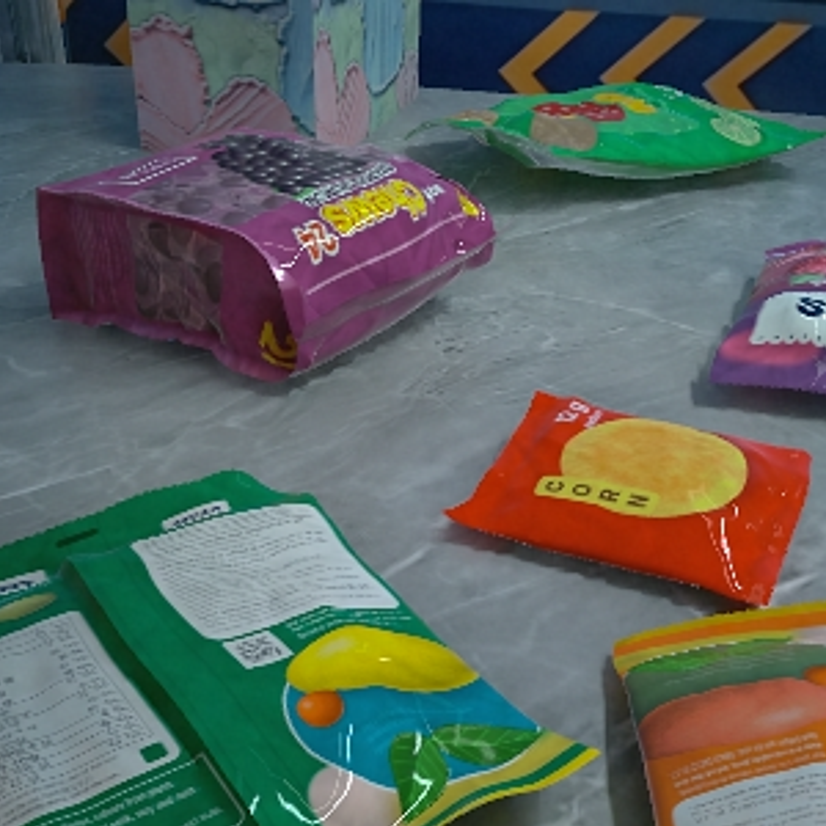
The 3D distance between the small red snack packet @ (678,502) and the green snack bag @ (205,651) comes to 16 cm.
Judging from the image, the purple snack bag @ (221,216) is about 17 cm long.
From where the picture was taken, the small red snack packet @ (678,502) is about 38 cm away.
